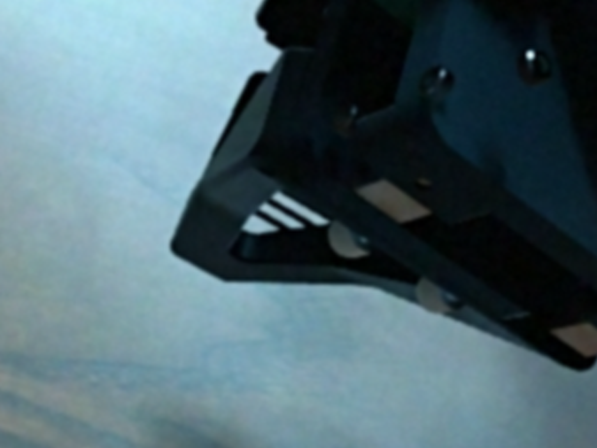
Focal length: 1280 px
- I'm trying to figure out if point (x=318, y=148) or point (x=301, y=230) is closer to the camera. Which? Return JSON.
- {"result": "point (x=318, y=148)"}
- In terms of distance from the camera, by what margin does point (x=53, y=118) exceed point (x=256, y=127)? Report lengths in metres. Return JSON.
- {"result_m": 0.183}
- How much is the distance from point (x=318, y=148) to point (x=35, y=249)? Report lengths in metres. Return JSON.
- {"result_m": 0.193}
- Kindly provide the distance between point (x=301, y=230) and point (x=12, y=150). Report lengths in metres. Return JSON.
- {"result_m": 0.148}
- Range to point (x=141, y=414)? Report lengths in metres. Return JSON.
- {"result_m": 0.329}
- If you stretched a string from point (x=53, y=118) straight to point (x=256, y=127), how long would it be? Report lengths in metres. Return JSON.
- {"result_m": 0.194}
- Depth to point (x=35, y=249), please. Report lengths in metres. Return JSON.
- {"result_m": 0.343}
- How much distance separates the camera from point (x=12, y=150)? Report lengths in metres. Return JSON.
- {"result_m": 0.355}
